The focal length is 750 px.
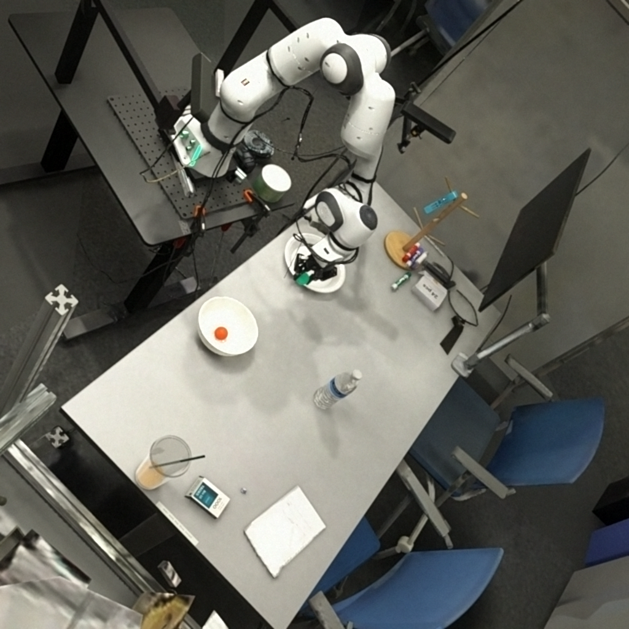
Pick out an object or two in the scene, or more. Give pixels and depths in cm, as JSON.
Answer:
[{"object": "white bowl", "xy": [243, 326], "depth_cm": 214.3}, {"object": "chair", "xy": [558, 435], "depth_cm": 268.5}, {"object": "white slab", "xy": [299, 525], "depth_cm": 196.5}]

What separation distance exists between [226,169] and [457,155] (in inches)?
51.61

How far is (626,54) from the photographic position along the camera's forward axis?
2.666m

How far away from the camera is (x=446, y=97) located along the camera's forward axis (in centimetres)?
311.1

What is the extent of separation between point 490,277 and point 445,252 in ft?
0.788

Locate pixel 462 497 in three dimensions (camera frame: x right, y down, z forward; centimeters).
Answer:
(53.8, 66.8, 272.2)

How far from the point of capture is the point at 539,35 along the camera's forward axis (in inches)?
109.76

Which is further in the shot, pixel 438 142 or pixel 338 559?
pixel 438 142

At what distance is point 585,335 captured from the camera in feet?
10.992

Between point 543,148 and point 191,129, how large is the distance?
4.996 ft

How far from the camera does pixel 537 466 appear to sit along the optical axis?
2.573 meters

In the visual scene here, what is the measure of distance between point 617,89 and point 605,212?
1.617 feet

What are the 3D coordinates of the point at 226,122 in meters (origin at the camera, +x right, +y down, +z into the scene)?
(-0.246, -0.536, 2.086)

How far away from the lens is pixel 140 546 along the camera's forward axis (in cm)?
207.7

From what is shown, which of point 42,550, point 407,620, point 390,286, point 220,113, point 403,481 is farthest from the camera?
point 390,286

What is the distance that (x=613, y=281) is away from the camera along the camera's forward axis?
123.76 inches

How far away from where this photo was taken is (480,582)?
6.586ft

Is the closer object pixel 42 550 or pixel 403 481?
pixel 42 550
